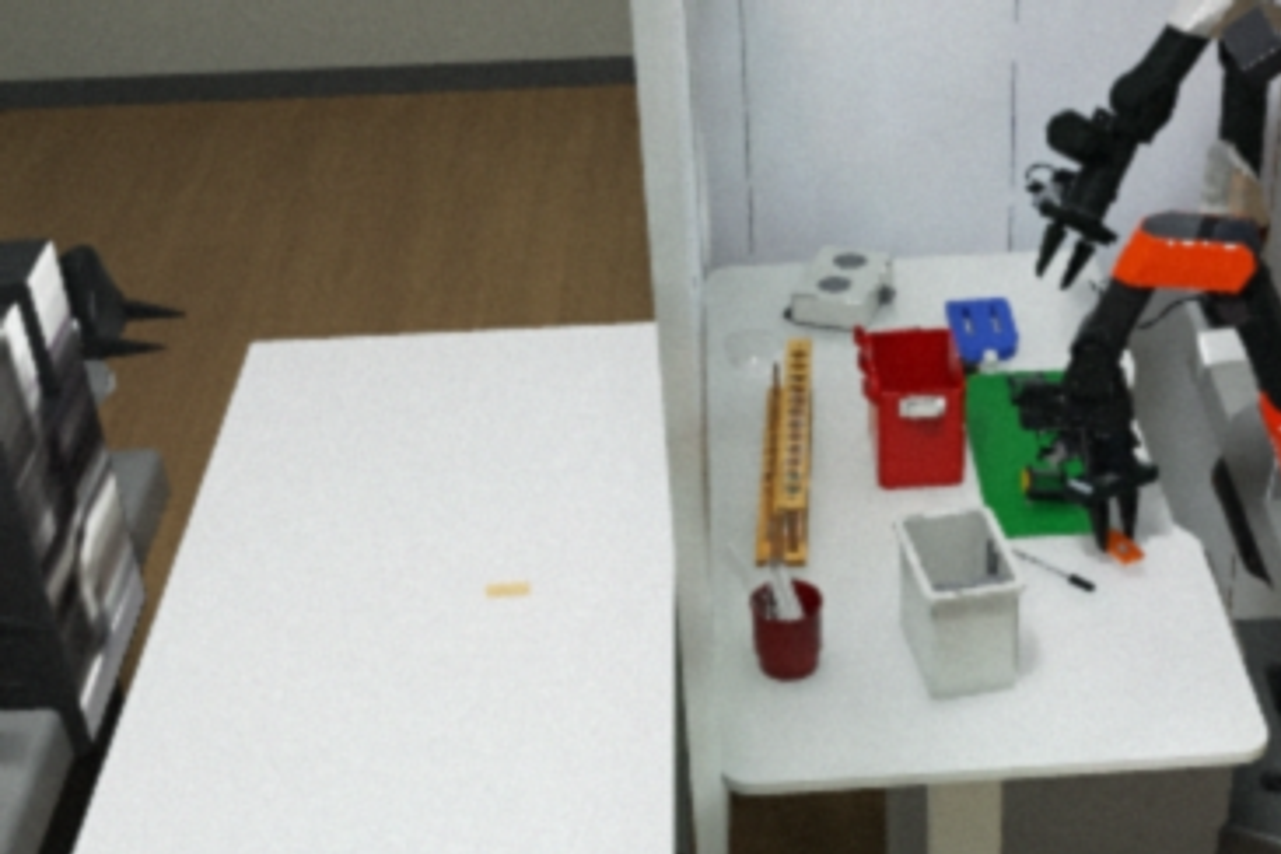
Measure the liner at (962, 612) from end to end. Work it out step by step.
Physical span ≈ 21.3 cm
Edges: (955, 507), (969, 696)
Span in the image = √((969 − 955)² + (696 − 507)²) = 190 px
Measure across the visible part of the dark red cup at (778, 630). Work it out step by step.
Physical span ≈ 7.5 cm
Edges: (753, 630), (822, 630)
Span in the image = 822 − 753 = 69 px
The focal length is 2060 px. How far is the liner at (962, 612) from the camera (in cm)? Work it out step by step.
Depth = focal length × physical span / span in the image = 2060 × 21.3 / 190 = 230.9 cm
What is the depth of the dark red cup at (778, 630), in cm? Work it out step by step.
Depth = focal length × physical span / span in the image = 2060 × 7.5 / 69 = 223.9 cm
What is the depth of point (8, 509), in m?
2.109
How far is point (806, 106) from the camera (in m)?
2.983
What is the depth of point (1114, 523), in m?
2.538
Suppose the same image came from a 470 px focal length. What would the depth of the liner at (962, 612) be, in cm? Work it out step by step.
Depth = focal length × physical span / span in the image = 470 × 21.3 / 190 = 52.7 cm
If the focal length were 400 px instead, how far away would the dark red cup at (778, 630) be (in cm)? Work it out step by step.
Depth = focal length × physical span / span in the image = 400 × 7.5 / 69 = 43.5 cm
